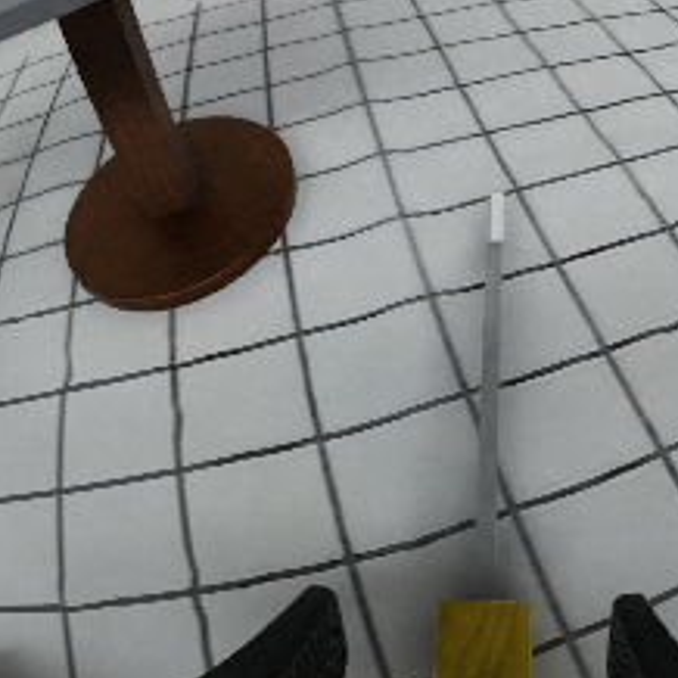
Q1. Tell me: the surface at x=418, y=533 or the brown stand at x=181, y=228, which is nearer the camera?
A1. surface at x=418, y=533

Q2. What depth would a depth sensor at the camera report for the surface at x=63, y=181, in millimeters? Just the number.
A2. 293

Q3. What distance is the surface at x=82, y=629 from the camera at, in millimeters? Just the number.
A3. 172

